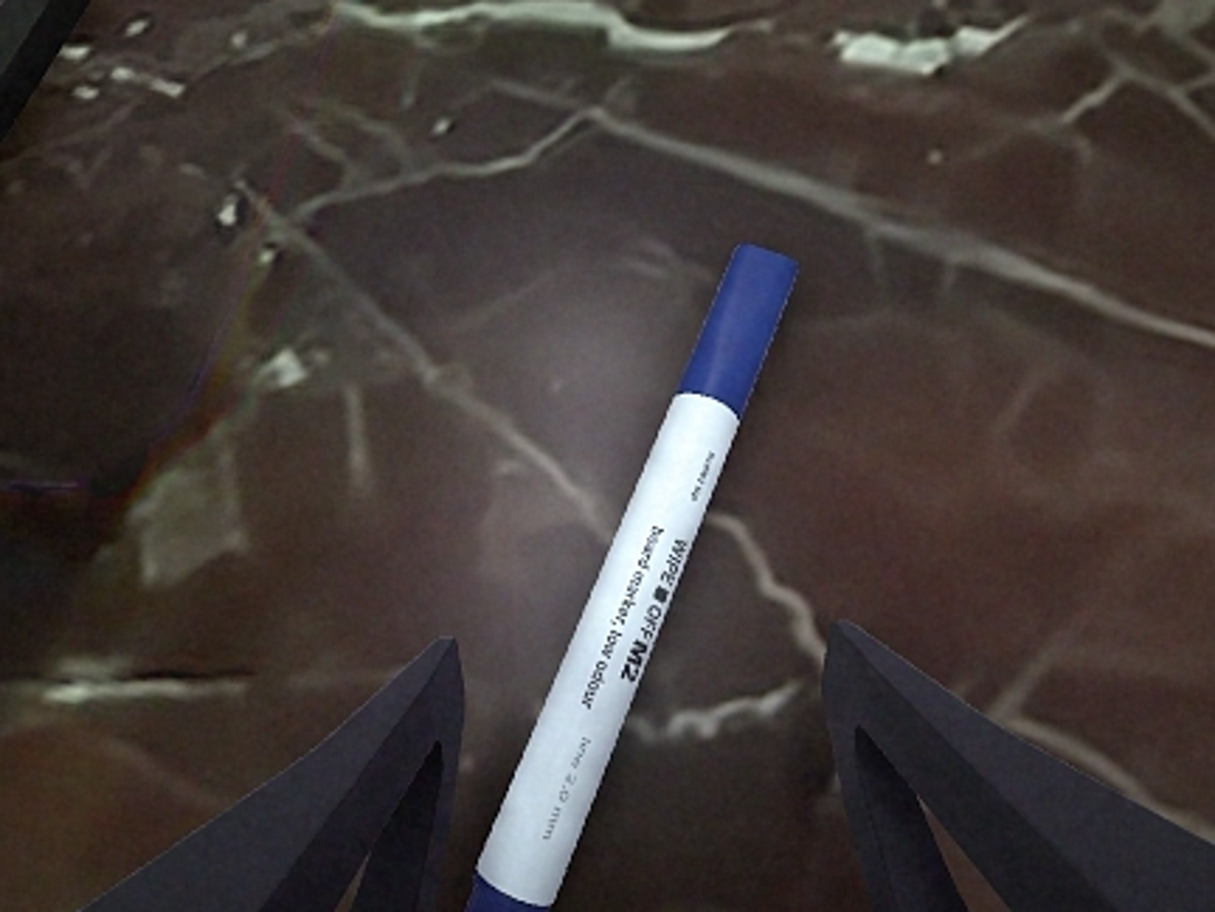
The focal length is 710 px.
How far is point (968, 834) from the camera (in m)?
0.067
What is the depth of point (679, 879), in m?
0.139
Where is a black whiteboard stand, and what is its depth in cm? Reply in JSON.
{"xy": [15, 63], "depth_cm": 19.3}
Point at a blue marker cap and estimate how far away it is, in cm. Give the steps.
Location: (718, 350)
Edge pixels: (706, 316), (770, 341)
Size in the image = sqrt((770 - 706)**2 + (341 - 316)**2) = 69 px
Physical size ~ 1.5 cm
Distance from the camera = focal length * physical size / size in the image = 710 * 1.5 / 69 = 15.4 cm
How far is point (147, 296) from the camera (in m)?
0.180
